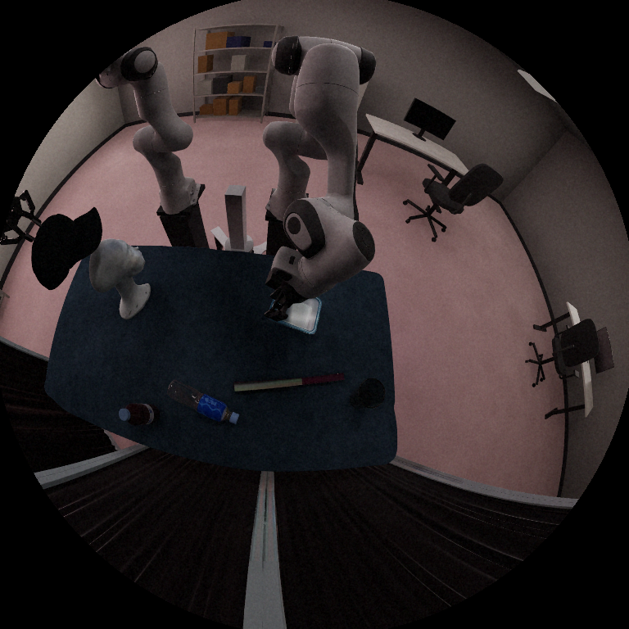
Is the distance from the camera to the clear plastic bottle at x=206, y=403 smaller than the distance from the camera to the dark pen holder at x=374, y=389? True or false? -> True
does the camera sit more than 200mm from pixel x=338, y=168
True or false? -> True
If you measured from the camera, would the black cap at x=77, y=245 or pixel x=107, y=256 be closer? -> The black cap at x=77, y=245 is closest.
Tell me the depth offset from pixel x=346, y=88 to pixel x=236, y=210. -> It's 692mm deeper.
